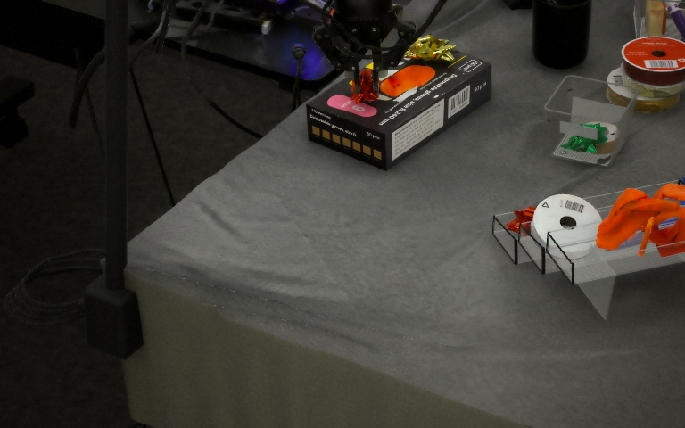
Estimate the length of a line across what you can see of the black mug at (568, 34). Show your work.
True size ≈ 7.9 cm
Endpoints: (532, 33), (589, 35)
Size in pixels = √((589 - 532)² + (35 - 33)²) = 57 px
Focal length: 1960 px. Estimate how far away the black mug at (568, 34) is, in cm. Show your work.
Distance from the camera = focal length · true size / size in pixels = 1960 · 7.9 / 57 = 271.6 cm
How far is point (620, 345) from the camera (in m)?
2.218
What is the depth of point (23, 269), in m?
3.627
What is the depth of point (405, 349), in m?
2.213
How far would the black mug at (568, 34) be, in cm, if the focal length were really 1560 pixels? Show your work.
Distance from the camera = focal length · true size / size in pixels = 1560 · 7.9 / 57 = 216.2 cm
